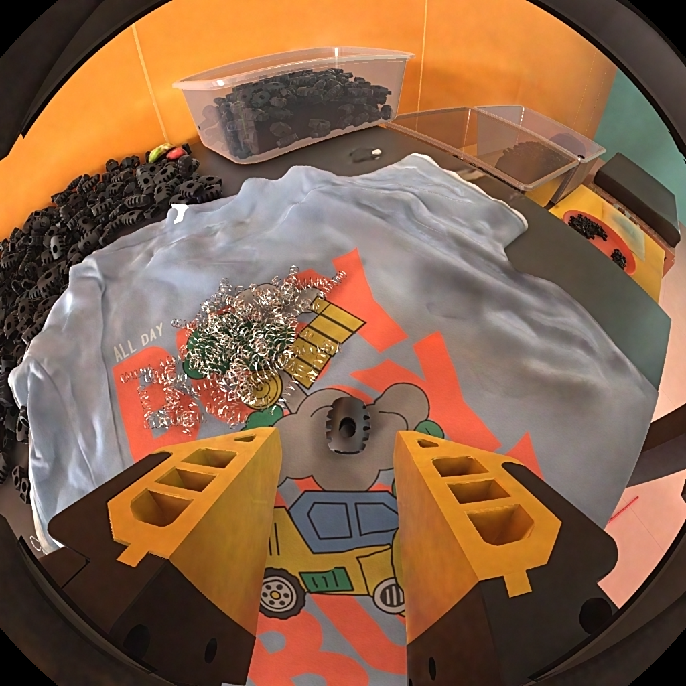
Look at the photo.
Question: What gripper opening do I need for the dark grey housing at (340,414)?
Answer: 1.7 cm

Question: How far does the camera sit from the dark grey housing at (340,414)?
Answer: 10.9 cm

